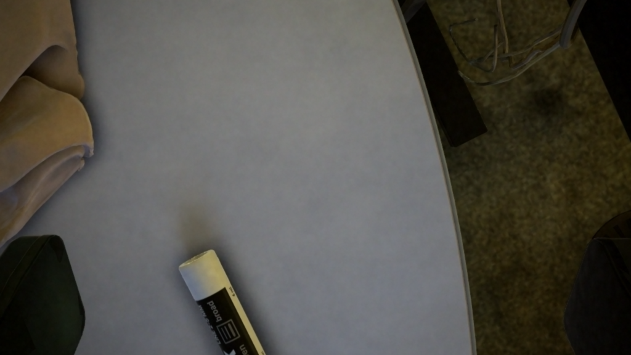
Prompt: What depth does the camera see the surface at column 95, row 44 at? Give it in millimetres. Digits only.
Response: 265

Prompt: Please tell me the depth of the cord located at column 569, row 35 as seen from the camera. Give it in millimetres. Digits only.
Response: 244

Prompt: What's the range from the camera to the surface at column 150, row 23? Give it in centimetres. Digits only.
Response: 26.4

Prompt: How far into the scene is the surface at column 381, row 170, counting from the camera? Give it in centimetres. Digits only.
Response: 27.0

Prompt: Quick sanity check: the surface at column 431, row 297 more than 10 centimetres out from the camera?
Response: Yes.

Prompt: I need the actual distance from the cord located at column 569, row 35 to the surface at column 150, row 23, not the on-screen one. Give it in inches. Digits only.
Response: 7.5

